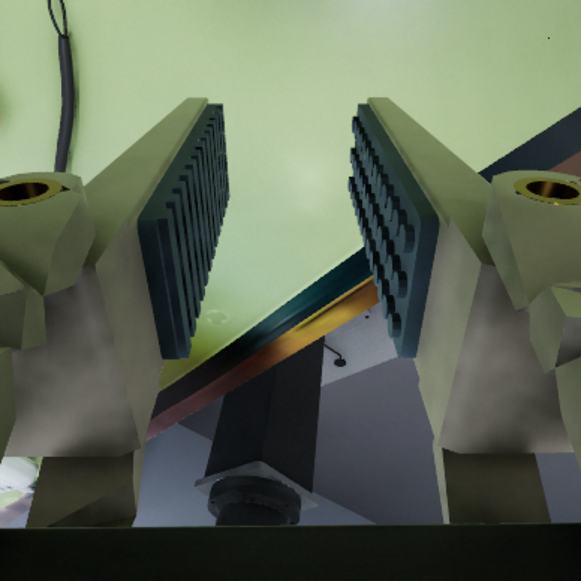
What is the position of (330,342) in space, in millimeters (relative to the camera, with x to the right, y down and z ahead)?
(88, 114, 1087)

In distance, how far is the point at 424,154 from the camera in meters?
0.065

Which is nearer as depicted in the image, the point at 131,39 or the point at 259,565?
the point at 259,565

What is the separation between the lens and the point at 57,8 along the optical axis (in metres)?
0.231

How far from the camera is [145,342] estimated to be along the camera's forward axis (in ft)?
0.174

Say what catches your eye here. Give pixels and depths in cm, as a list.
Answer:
- black looped cord (65, 69): 24.3 cm

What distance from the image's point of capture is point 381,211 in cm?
7.2

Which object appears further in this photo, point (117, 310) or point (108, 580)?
point (117, 310)

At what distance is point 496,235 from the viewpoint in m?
0.038

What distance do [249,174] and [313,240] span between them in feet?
0.192

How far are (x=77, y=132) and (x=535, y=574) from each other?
0.303 metres

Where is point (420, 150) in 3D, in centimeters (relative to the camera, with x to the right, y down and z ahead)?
(1.8, -1.9, 6.7)

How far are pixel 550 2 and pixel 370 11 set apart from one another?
7.5 cm

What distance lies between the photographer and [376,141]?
0.247 feet

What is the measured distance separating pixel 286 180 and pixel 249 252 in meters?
0.061

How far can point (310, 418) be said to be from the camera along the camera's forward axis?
806 millimetres

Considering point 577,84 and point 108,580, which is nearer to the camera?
point 108,580

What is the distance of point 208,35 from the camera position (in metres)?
0.232
